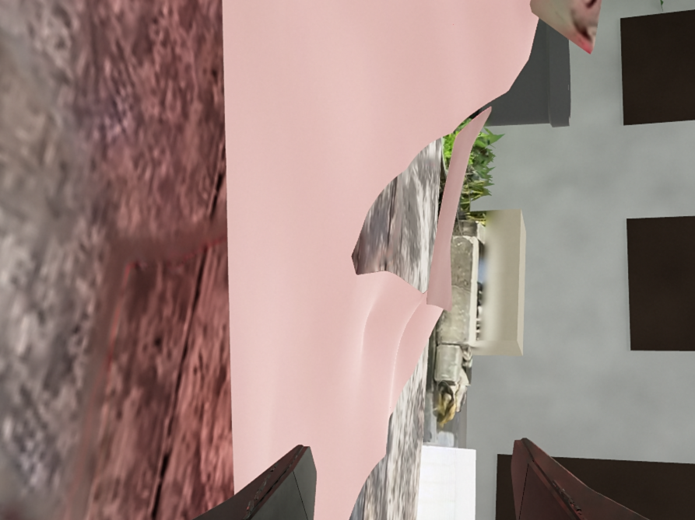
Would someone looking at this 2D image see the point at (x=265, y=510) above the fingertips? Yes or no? No.
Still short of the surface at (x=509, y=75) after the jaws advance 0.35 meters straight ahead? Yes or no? No.
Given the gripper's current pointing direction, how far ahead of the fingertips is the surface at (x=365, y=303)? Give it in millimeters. It's 127 millimeters.
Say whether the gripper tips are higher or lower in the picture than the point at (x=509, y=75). In the picture, the gripper tips appear lower than the point at (x=509, y=75).
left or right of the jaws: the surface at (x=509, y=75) Confirmed: right.
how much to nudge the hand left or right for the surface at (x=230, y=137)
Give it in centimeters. About 4.4 centimeters left.
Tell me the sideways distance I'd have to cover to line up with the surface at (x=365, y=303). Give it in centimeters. Best guess: 1.8 centimeters left.
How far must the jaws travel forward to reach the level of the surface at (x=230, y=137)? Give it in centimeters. Roughly 6.3 centimeters ahead of the tips.
